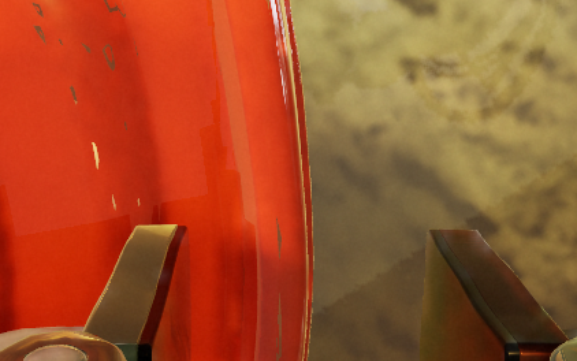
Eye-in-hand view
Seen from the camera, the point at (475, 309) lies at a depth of 0.09 meters.
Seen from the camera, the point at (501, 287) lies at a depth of 0.09 meters.
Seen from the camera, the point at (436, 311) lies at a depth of 0.11 meters.
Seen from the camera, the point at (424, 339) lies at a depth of 0.12 meters.
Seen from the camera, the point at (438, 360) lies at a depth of 0.11 meters.
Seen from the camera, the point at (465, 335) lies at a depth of 0.09 meters.
